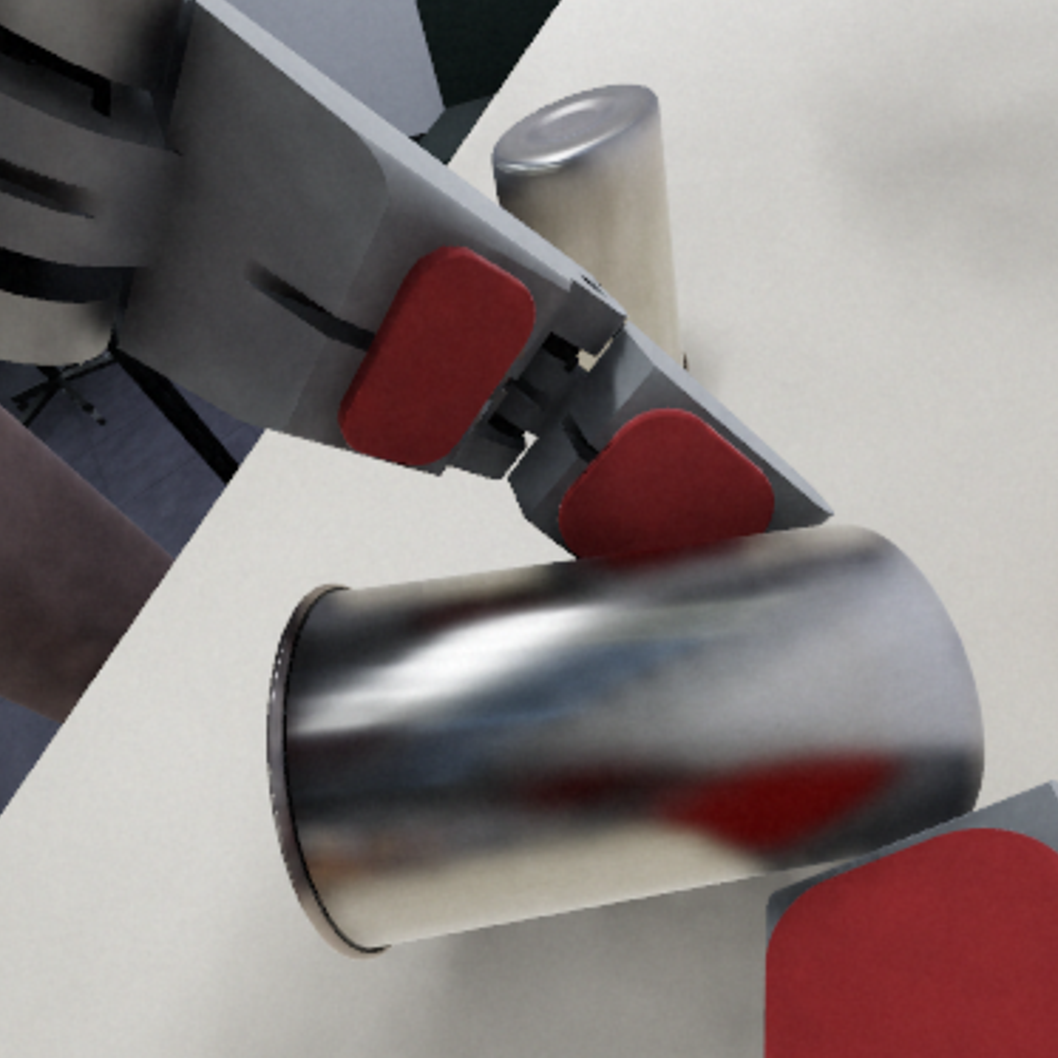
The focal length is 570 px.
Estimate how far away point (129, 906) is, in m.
0.16
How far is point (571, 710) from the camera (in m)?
0.07
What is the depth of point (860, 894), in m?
0.06
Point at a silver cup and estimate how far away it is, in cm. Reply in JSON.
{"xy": [483, 804], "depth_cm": 6.8}
